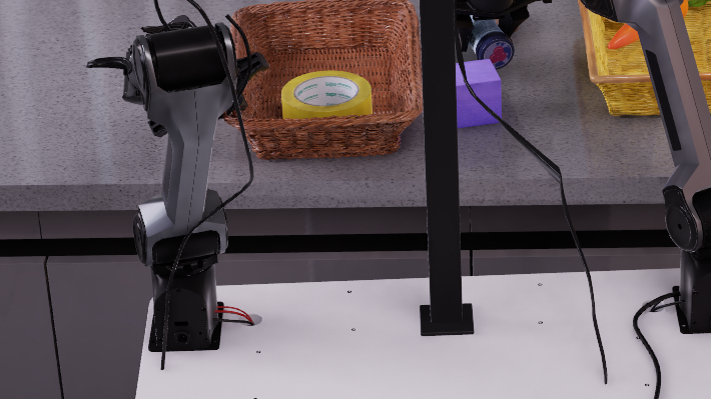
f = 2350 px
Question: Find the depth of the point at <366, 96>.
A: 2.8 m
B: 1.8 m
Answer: A

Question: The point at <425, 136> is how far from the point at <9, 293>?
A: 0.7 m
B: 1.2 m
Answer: A

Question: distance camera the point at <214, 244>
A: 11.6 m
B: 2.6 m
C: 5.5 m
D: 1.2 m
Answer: B

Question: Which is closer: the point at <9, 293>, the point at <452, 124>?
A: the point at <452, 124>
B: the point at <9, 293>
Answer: A

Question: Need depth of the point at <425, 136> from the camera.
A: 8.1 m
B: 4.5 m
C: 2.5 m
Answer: C

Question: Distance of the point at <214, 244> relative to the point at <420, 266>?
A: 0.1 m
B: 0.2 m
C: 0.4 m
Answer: C

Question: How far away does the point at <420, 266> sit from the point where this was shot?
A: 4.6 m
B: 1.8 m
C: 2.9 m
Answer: C

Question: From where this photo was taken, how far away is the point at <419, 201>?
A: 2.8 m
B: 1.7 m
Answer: A

